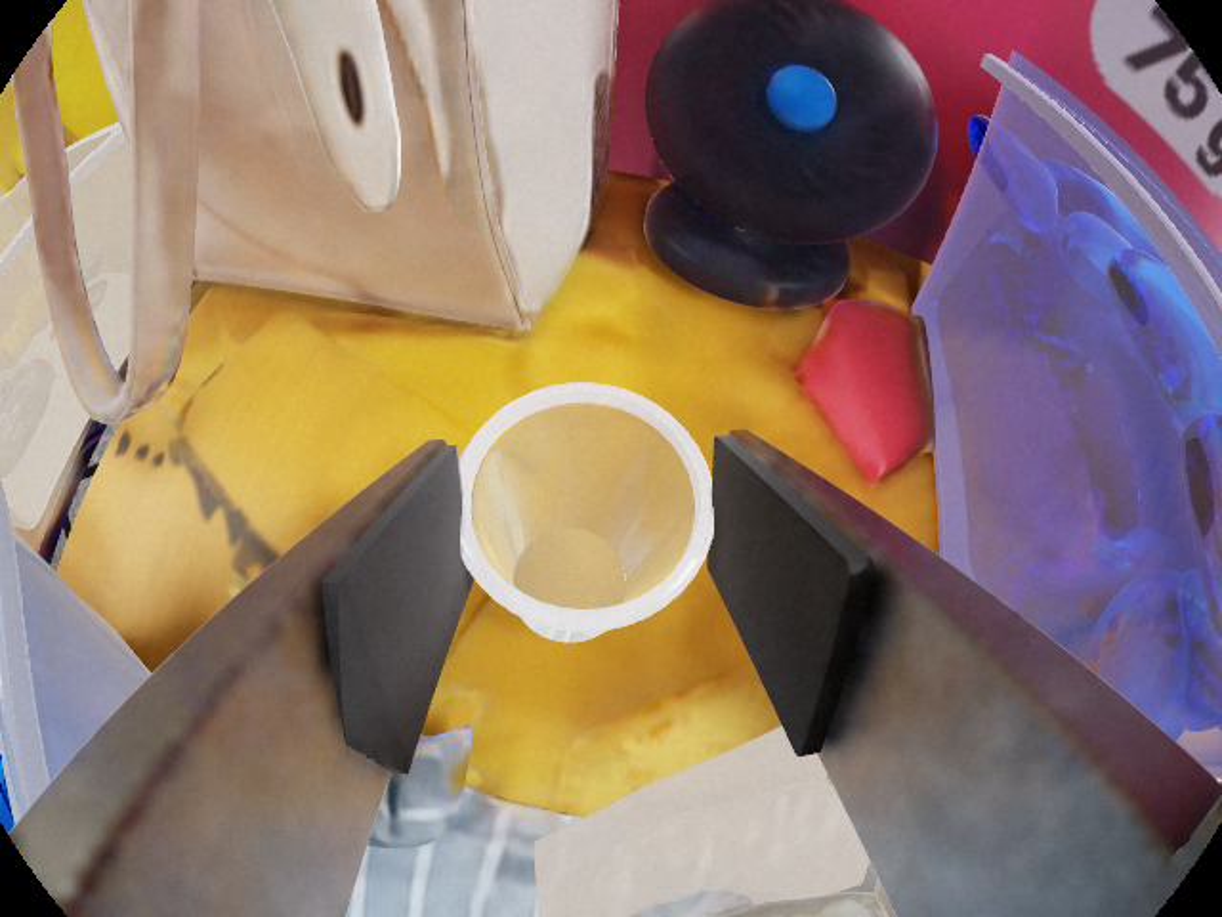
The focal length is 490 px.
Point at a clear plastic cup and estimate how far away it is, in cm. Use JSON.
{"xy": [610, 463], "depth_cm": 11.6}
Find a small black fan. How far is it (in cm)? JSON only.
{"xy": [812, 153], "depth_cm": 16.2}
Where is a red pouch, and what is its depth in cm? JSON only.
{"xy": [846, 358], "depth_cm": 18.6}
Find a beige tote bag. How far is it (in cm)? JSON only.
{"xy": [245, 155], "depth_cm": 10.0}
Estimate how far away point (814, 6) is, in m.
0.124
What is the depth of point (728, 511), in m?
0.082
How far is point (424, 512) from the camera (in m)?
0.067
